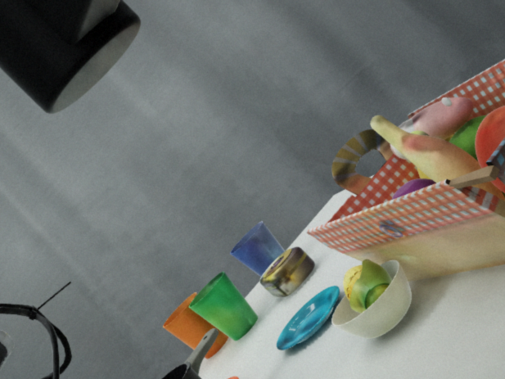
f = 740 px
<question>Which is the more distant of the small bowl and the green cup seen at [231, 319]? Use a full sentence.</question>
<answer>Checking the small bowl against the green cup seen at [231, 319], the farther from the camera turns out to be the green cup.</answer>
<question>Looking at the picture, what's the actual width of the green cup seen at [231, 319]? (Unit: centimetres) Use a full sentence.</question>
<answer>From the image, the width of the green cup seen at [231, 319] is estimated at 6.1cm.</answer>
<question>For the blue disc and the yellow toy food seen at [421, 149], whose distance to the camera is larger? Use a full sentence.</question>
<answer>Checking the blue disc against the yellow toy food seen at [421, 149], the farther from the camera turns out to be the blue disc.</answer>
